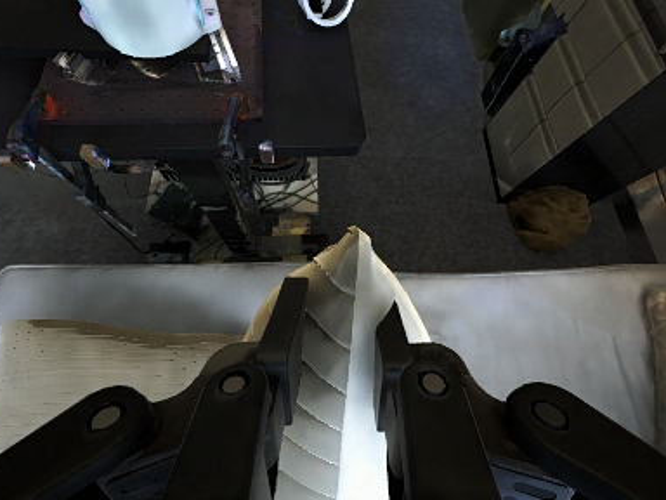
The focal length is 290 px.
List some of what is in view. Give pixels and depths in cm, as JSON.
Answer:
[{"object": "filing cabinet drawer", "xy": [526, 136], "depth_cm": 113.9}]

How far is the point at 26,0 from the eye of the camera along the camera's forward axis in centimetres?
41.9

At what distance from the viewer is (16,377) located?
0.46m

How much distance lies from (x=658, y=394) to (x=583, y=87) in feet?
2.88

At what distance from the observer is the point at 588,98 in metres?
0.90

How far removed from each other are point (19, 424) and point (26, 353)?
0.345ft

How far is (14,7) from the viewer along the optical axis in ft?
1.35

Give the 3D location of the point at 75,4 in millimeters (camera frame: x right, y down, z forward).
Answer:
(-367, -350, 425)

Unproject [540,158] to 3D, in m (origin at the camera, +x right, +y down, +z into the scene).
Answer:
(0.761, -0.330, 1.067)

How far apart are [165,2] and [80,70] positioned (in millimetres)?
160

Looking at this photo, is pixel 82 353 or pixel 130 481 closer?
pixel 130 481

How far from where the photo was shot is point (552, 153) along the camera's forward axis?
3.360 feet

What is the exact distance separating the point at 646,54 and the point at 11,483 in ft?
4.03

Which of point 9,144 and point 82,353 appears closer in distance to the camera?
point 9,144

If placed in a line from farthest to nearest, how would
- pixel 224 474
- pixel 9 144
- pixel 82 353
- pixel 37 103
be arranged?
pixel 82 353 → pixel 37 103 → pixel 9 144 → pixel 224 474

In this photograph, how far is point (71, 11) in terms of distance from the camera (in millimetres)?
420

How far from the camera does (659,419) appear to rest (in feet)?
2.13

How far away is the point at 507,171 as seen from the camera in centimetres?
124.2
